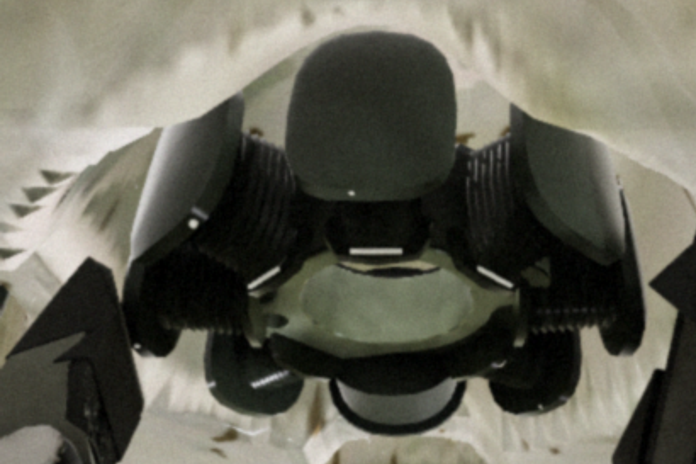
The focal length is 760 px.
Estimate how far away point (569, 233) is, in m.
0.099
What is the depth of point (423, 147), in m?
0.094
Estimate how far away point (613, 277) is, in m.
0.125
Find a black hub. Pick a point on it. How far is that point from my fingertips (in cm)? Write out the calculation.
Where the fingertips would meet: at (394, 279), depth ≈ 14.1 cm
Black hub: at (265, 238), depth ≈ 10.9 cm
Forward = object depth - fingertip depth = 10.9 - 14.1 = -3.2 cm
Right of the fingertips ≈ -1.7 cm
Down from the fingertips ≈ -0.9 cm
Straight-line distance = √(forward² + right² + down²) = √((-3.2)² + (-1.7)² + (-0.9)²) = 3.7 cm
